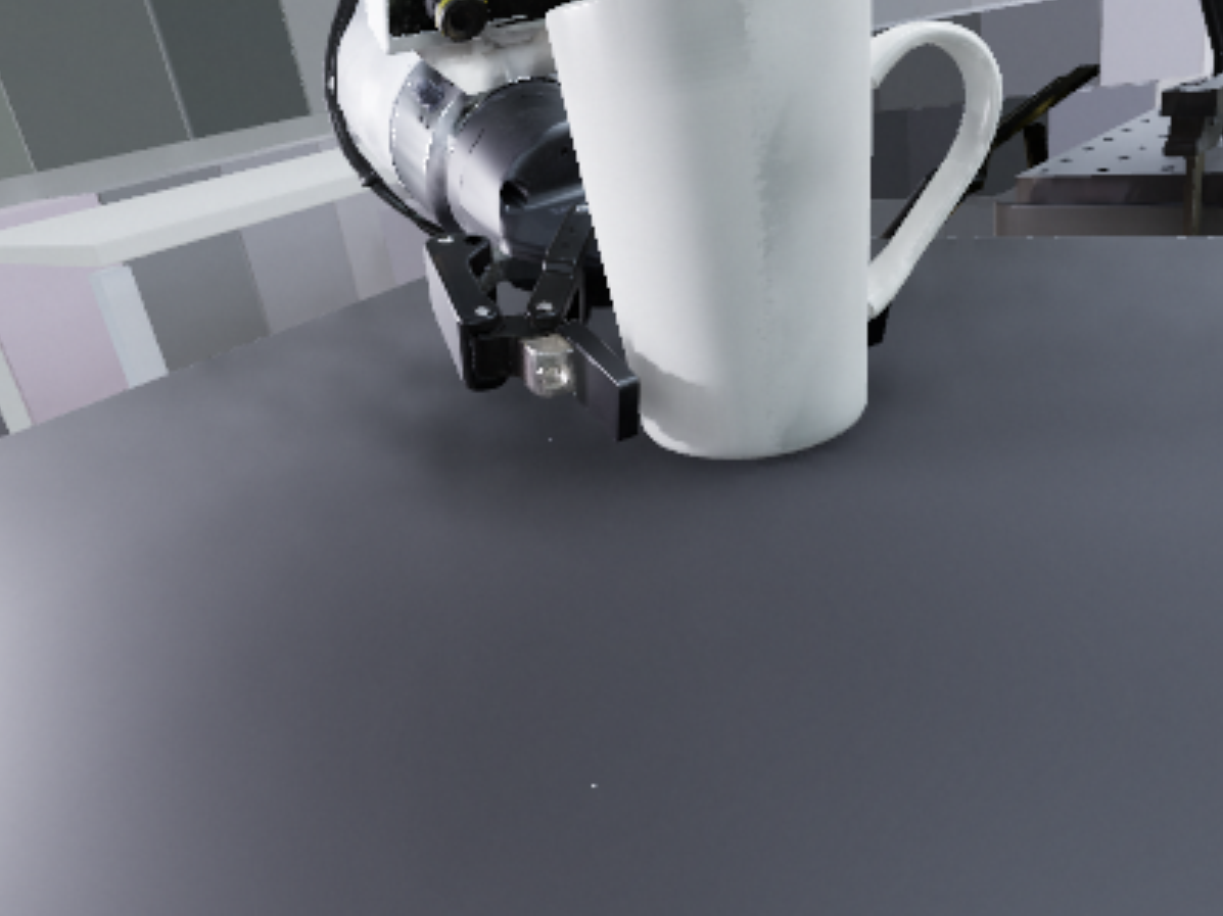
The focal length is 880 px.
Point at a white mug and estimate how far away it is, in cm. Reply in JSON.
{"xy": [691, 68], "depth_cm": 20.4}
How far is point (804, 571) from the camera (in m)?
0.193
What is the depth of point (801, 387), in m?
0.237
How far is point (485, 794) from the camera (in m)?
0.151
